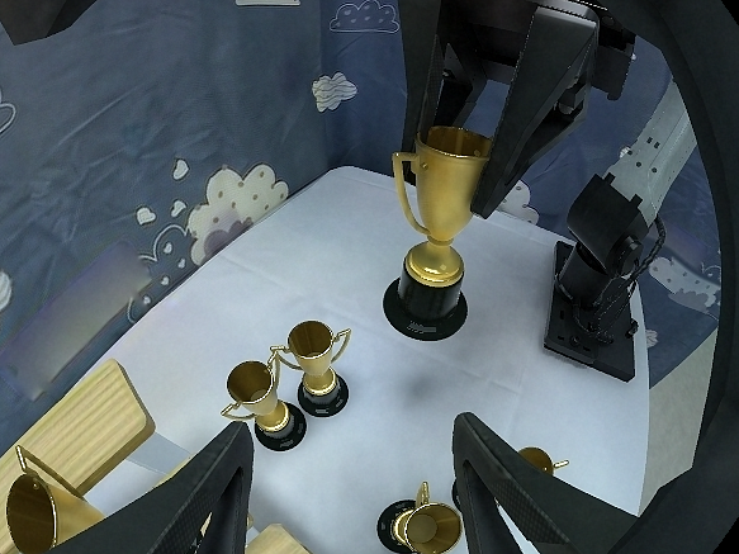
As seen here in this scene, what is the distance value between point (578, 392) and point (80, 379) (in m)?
0.571

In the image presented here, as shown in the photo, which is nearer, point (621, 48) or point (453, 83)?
point (621, 48)

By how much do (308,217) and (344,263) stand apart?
118mm

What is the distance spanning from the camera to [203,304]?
34.1cm

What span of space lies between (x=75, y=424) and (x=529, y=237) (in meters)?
0.558

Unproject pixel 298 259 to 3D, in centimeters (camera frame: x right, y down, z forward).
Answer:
(-9.3, -2.3, 40.2)

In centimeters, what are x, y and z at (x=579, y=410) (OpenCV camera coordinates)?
(22.1, 13.9, 25.6)

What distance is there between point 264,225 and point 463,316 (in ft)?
1.223

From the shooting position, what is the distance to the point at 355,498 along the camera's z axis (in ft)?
0.684

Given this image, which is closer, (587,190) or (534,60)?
(534,60)

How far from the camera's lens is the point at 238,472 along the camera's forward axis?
0.076 m

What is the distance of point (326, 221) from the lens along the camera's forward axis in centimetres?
46.3

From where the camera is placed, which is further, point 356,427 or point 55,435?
point 356,427

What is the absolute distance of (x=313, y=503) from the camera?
0.203m

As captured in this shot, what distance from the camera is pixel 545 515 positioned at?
0.136 feet

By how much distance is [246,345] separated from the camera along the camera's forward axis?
30.7 centimetres

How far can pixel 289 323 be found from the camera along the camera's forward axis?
0.330 metres
